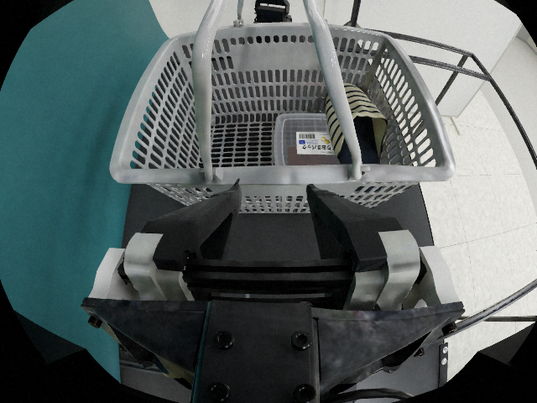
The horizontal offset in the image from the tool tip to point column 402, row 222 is 279 millimeters right.
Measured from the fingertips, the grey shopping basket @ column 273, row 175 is 85 millimeters away.
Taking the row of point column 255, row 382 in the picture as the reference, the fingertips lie above it.
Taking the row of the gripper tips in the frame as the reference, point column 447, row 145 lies above it.
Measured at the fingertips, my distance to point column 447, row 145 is 259 millimeters.
